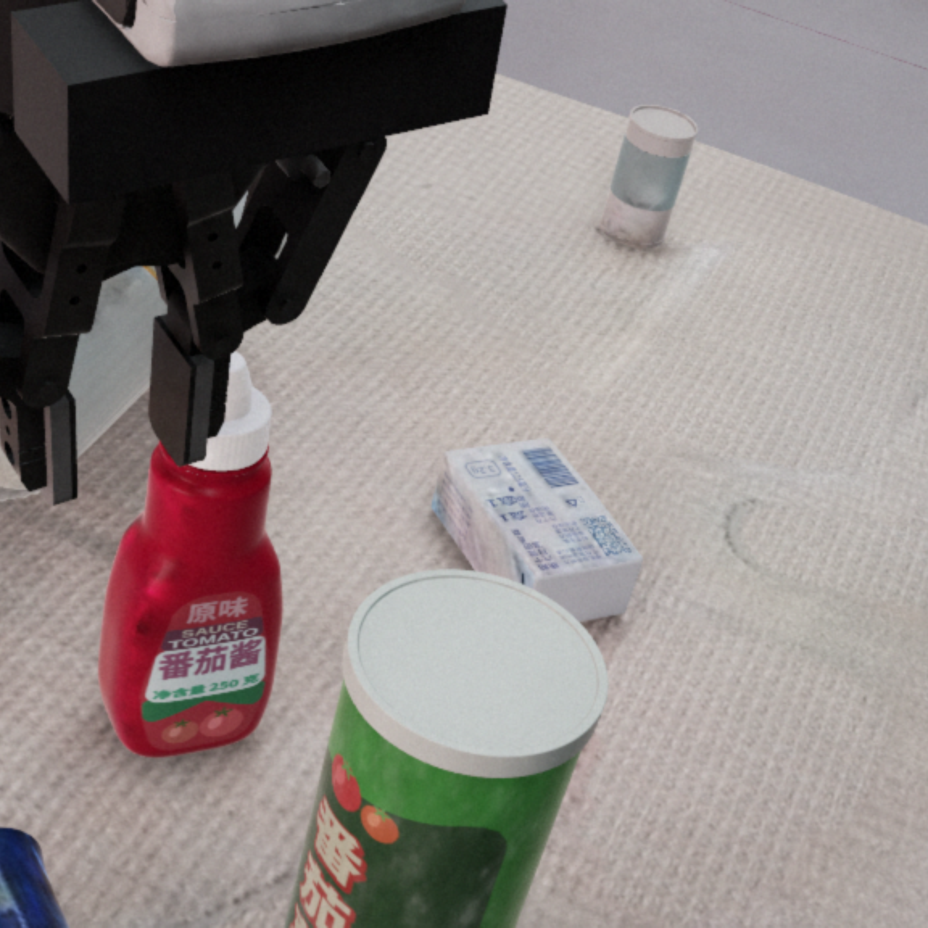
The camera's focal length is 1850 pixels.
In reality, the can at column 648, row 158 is 4.1 cm wide.
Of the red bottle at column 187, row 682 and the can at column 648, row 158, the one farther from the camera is the can.
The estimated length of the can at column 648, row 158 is 8.5 cm.
